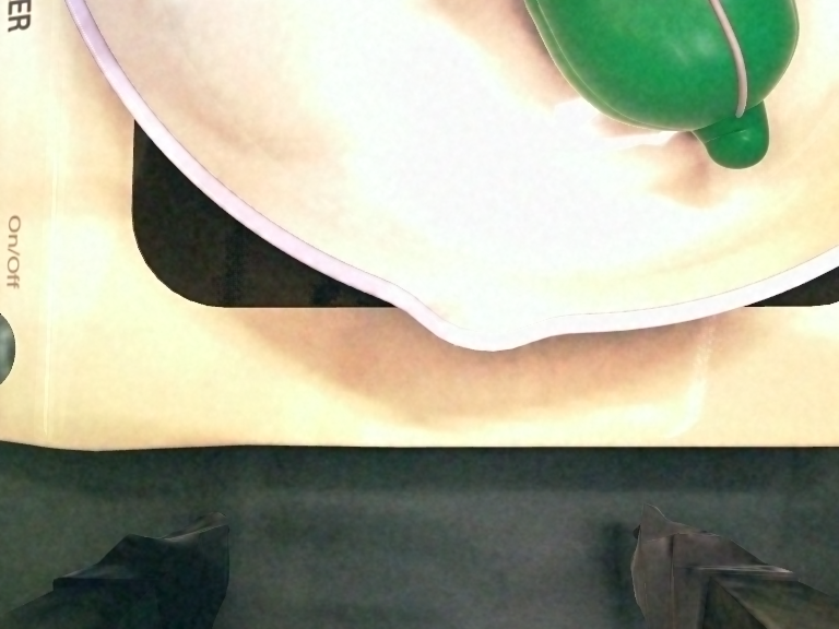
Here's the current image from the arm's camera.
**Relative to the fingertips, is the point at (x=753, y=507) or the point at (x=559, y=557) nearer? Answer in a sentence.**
It's the point at (x=559, y=557).

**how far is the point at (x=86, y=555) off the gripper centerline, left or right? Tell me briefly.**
2.4 inches left, more or less.

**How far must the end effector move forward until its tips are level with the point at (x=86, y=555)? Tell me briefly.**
0.3 inches in the pointing direction.

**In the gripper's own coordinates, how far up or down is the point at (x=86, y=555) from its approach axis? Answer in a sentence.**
It's 0.5 inches down.

